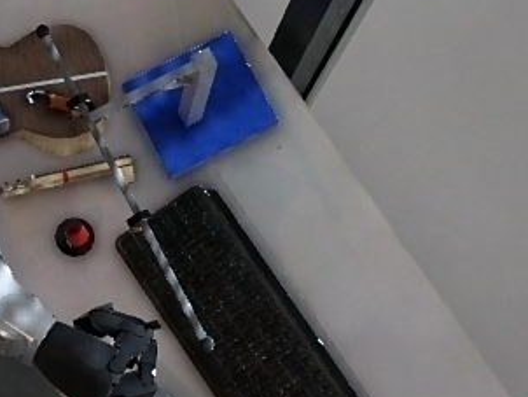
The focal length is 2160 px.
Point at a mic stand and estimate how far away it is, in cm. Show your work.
Location: (72, 235)
Opposite edges: (74, 216), (74, 257)
Span in the image = 257 − 216 = 41 px
True span ≈ 4.5 cm
Depth = focal length × true span ÷ span in the image = 2160 × 4.5 ÷ 41 = 237.1 cm
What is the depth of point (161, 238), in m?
2.43
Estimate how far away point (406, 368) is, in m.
2.41
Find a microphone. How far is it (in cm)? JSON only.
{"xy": [2, 123], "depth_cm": 244.7}
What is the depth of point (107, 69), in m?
2.49
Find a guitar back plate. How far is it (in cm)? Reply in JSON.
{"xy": [2, 77], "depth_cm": 248.0}
